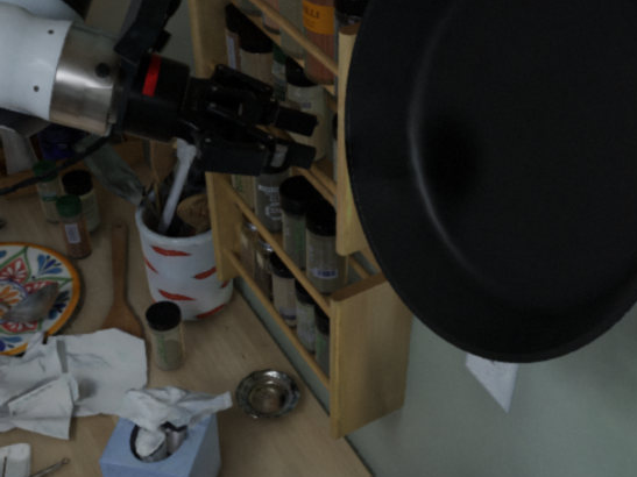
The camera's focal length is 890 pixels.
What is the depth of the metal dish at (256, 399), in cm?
129.3
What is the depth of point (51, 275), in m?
1.467
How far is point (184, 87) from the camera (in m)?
0.759
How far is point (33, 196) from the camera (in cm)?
163.4
